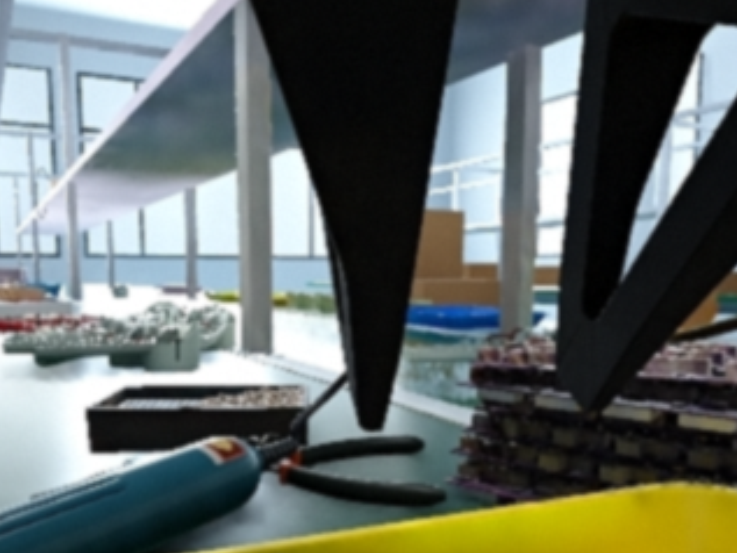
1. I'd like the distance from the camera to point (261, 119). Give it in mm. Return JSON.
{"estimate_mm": 915}
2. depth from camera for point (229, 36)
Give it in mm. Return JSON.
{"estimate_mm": 1056}
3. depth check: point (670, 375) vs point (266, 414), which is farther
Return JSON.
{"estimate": "point (266, 414)"}
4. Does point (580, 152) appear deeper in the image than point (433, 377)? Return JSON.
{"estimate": false}
